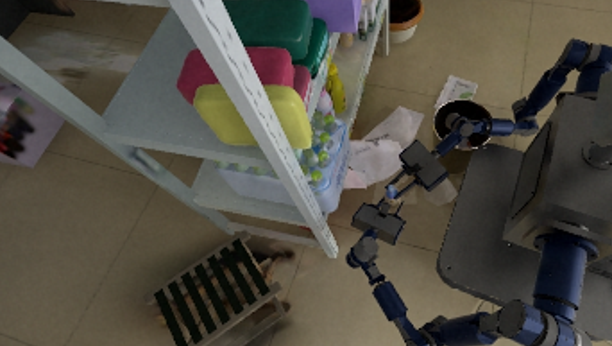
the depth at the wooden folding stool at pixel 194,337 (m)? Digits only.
1.122
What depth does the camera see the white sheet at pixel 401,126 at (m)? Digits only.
1.632
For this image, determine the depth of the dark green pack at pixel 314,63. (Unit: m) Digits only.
0.831
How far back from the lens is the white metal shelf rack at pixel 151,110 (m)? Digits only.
0.922
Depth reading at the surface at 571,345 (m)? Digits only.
0.525
